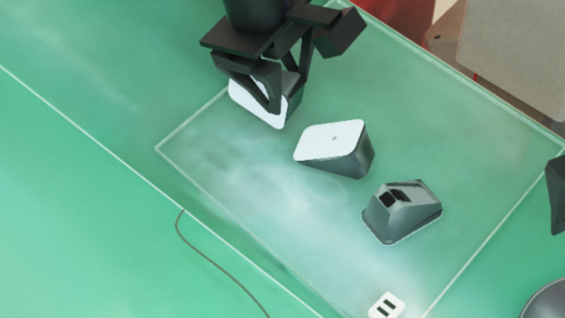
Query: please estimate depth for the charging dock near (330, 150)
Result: 42.4in
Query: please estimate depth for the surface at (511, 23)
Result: 54.6in
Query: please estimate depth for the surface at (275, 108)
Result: 43.1in
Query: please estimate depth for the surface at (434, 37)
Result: 71.3in
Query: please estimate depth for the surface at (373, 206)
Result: 41.2in
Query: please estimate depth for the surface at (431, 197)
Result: 42.0in
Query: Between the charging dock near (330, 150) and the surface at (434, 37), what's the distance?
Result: 30.7in
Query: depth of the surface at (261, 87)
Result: 43.5in
